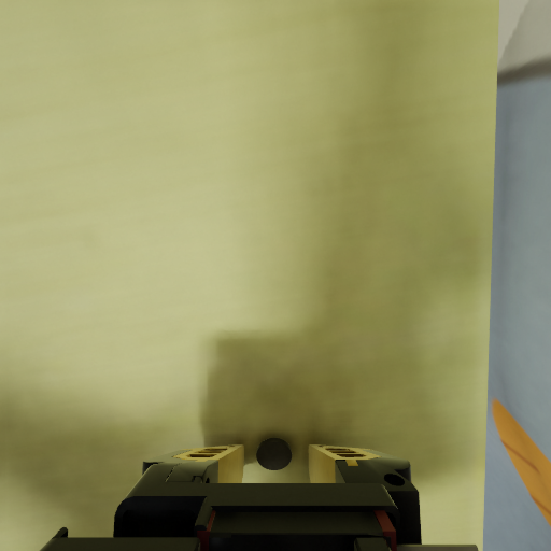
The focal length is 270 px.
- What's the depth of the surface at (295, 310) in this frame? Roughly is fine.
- Along the camera's viewing axis, the surface at (295, 310) is 13 cm out.
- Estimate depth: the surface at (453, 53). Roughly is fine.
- The depth at the surface at (453, 53) is 10 cm.
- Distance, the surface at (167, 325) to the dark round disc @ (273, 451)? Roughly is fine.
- The estimated distance from the dark round disc @ (273, 451) to the surface at (167, 325) is 9 cm.
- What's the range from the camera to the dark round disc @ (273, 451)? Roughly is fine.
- The estimated depth of the dark round disc @ (273, 451) from the camera is 14 cm.
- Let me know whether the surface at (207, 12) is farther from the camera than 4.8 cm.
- yes
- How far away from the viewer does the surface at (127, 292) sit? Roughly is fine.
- Measured from the camera, the surface at (127, 292) is 12 cm away.
